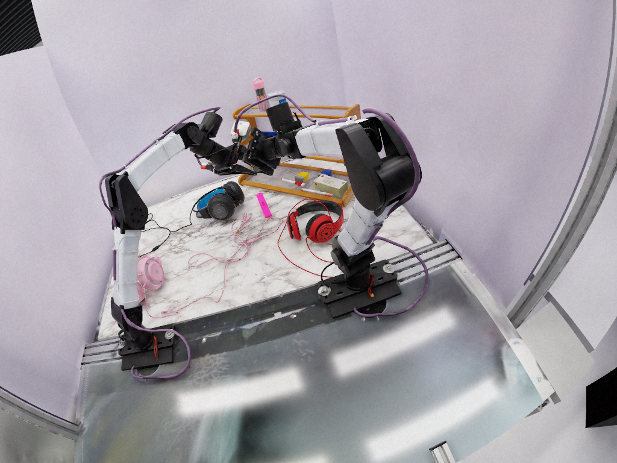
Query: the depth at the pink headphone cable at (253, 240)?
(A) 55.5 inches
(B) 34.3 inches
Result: B
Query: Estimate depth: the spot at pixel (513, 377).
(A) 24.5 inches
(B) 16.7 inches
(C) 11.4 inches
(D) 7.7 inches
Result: B
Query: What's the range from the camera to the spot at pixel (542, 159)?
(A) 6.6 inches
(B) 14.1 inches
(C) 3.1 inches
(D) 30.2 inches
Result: B
